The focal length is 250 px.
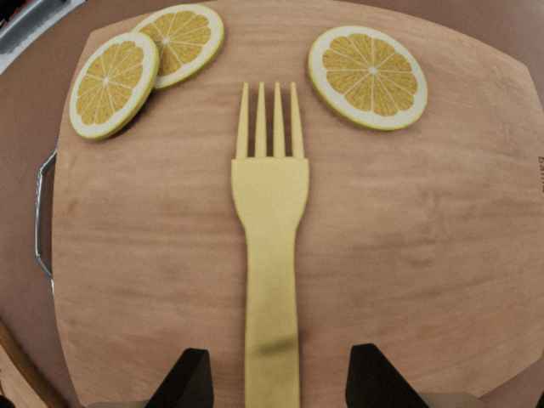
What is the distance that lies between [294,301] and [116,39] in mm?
148

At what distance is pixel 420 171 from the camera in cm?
9.2

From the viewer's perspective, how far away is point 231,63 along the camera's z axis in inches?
3.79

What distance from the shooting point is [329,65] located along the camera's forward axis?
9.2 cm

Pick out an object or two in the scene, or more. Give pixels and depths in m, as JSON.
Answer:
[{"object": "lemon slice", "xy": [371, 70], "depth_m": 0.091}, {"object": "yellow fork", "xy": [268, 322], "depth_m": 0.082}]

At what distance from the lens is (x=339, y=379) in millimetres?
84

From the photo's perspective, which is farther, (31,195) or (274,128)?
(31,195)

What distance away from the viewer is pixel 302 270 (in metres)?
0.089

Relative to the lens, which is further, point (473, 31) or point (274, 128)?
point (473, 31)

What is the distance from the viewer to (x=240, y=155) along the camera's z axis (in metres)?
0.088

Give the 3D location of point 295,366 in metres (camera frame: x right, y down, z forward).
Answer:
(0.009, 0.063, 0.081)

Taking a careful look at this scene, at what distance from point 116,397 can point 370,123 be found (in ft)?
0.589

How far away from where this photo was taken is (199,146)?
0.093 metres

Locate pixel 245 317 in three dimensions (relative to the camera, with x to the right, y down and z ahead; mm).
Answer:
(-10, 43, 87)

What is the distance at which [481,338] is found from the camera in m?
0.084

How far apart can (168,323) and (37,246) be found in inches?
3.79

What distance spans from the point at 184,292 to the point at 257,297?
0.097 feet
